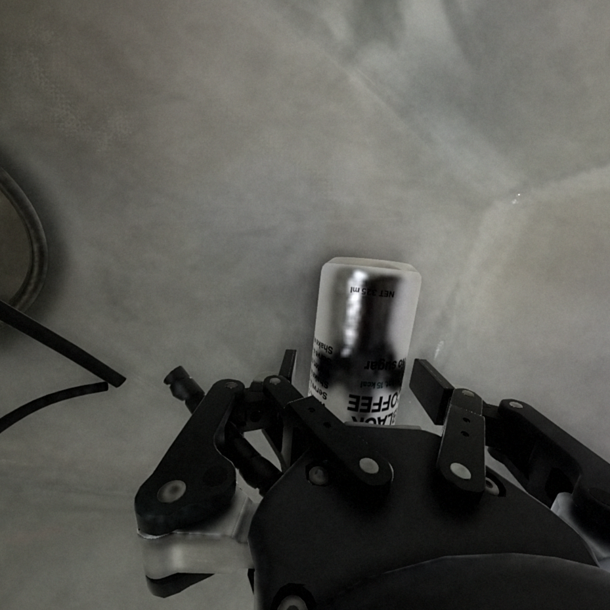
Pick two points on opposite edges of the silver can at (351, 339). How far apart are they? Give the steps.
Real size ≈ 5.3 cm
Opposite edges: (314, 336), (408, 346)
Size in the image = sqrt((408 - 314)^2 + (346 - 336)^2) = 95 px
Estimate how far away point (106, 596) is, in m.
0.113
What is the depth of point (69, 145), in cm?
12.0
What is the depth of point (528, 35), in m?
0.107
